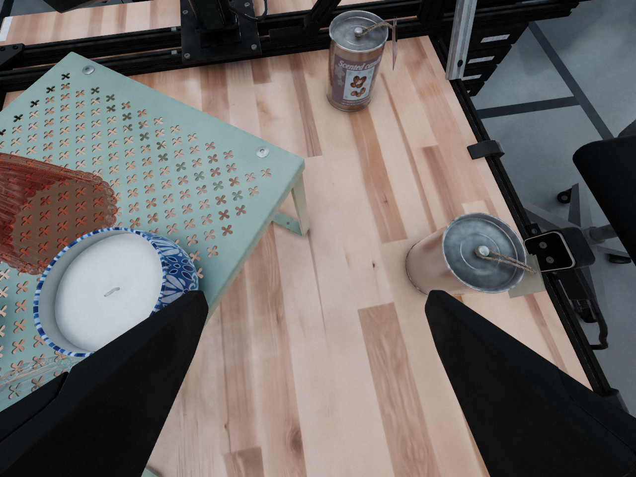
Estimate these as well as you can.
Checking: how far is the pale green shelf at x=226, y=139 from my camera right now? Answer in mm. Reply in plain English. Relative to the camera, the pale green shelf at x=226, y=139 sits at a depth of 169 mm.
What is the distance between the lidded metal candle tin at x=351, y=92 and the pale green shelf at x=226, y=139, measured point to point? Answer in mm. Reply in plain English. The lidded metal candle tin at x=351, y=92 and the pale green shelf at x=226, y=139 are 245 mm apart.
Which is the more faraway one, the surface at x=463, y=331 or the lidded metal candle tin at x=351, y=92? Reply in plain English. Of the two, the surface at x=463, y=331 and the lidded metal candle tin at x=351, y=92, the farther is the lidded metal candle tin at x=351, y=92.
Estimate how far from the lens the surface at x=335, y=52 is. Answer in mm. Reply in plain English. The depth of the surface at x=335, y=52 is 294 mm.
